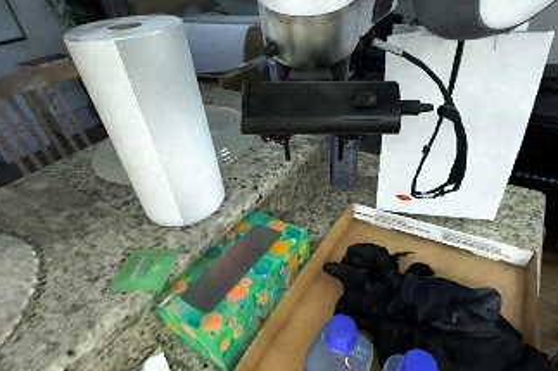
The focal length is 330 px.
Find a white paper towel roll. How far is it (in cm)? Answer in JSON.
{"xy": [163, 154], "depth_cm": 45.3}
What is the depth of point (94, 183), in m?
0.661
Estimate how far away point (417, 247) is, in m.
0.612
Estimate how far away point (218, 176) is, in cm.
55.5
